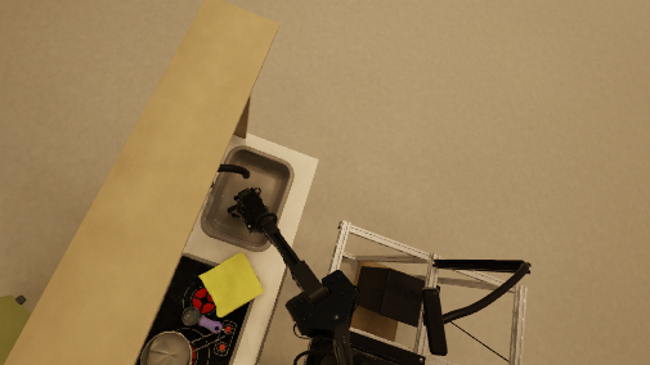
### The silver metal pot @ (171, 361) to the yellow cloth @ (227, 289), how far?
About 17cm

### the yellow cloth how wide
About 11cm

